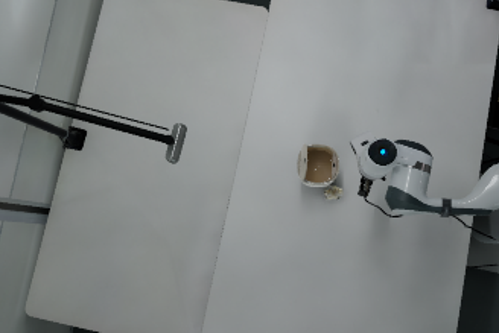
The physical width of the cream bin comes out to 0.4ft.
